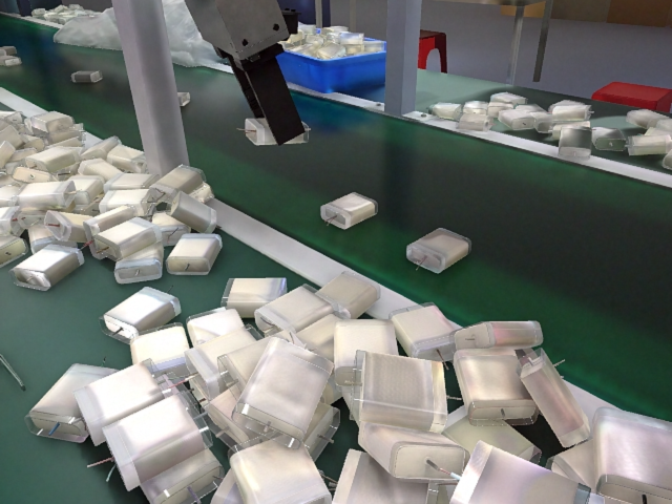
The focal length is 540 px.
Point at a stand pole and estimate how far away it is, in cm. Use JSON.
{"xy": [138, 28], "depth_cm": 56.9}
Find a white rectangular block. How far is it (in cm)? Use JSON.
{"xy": [48, 192], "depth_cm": 56.1}
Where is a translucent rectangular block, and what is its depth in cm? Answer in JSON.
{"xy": [260, 132], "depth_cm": 49.4}
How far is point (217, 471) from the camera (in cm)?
32.0
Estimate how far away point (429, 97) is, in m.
1.048
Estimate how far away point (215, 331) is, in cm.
41.5
